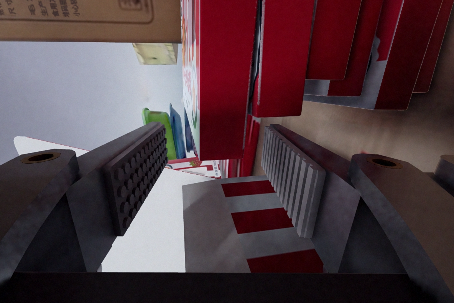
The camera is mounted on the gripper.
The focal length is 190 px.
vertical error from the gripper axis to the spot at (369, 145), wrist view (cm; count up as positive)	-2.0
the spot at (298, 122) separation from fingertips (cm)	20.0
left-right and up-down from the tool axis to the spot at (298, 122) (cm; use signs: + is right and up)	+11.4, -2.1
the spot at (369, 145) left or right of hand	right
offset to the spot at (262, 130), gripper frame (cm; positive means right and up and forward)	+9.2, -5.9, +27.5
